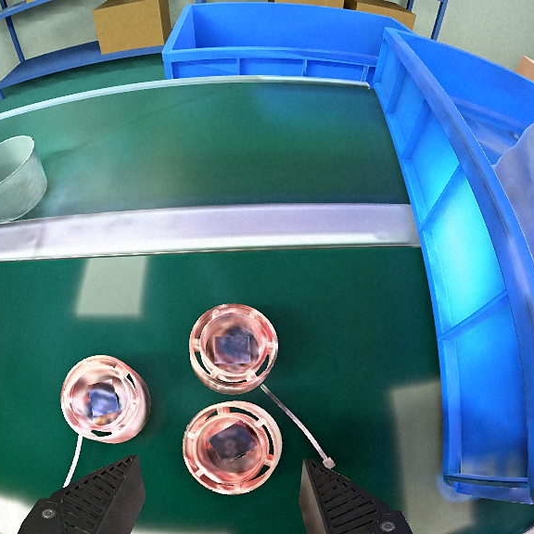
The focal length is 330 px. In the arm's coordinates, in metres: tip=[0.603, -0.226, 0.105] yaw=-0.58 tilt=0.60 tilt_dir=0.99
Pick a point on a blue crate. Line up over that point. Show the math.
Blue crate: at (472, 260)
Going straight down, the gripper lands at: (225, 468)
Error right in the image ≈ 0.178 m
Error up in the image ≈ 0.120 m
Image right, in the arm's axes = (cos(yaw), sin(yaw)) = (cos(-0.58), sin(-0.58)) = (0.836, -0.548)
Image up, in the arm's axes = (-sin(yaw), cos(yaw)) = (0.548, 0.836)
Move = error right · image right + error up · image up = 0.178 · (0.836, -0.548) + 0.120 · (0.548, 0.836) = (0.215, 0.003) m
New position = tip + move = (0.603, -0.226) + (0.215, 0.003) = (0.818, -0.223) m
Length of the move = √(0.215² + 0.003²) = 0.215 m
Lined up before the move (within 0.02 m)? 0.215 ≥ 0.02, so no
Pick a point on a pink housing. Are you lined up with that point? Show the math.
Pink housing: at (240, 351)
Going straight down, the gripper lands at: (225, 468)
Error right in the image ≈ 0.010 m
Error up in the image ≈ 0.075 m
Image right, in the arm's axes = (cos(yaw), sin(yaw)) = (cos(-0.58), sin(-0.58)) = (0.836, -0.548)
Image up, in the arm's axes = (-sin(yaw), cos(yaw)) = (0.548, 0.836)
Move = error right · image right + error up · image up = 0.010 · (0.836, -0.548) + 0.075 · (0.548, 0.836) = (0.049, 0.057) m
New position = tip + move = (0.603, -0.226) + (0.049, 0.057) = (0.652, -0.169) m
Length of the move = √(0.049² + 0.057²) = 0.075 m
Lined up (within 0.02 m)? 0.075 ≥ 0.02, so no
